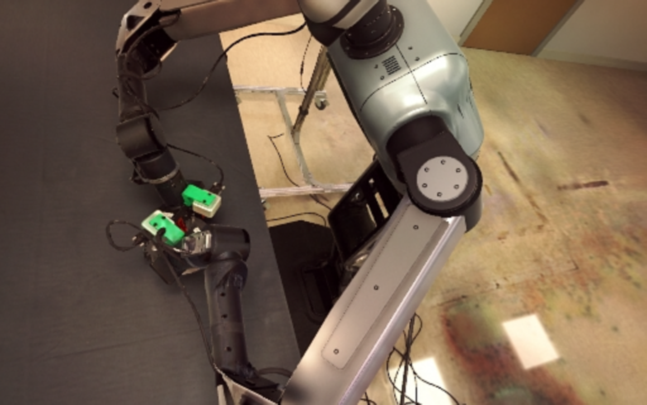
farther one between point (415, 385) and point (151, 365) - Point (415, 385).
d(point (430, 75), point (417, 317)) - 165.1 cm.
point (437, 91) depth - 53.3 cm.
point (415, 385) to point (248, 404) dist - 149.2 cm.
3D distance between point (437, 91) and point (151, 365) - 63.7 cm.
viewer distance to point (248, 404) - 48.4 cm.
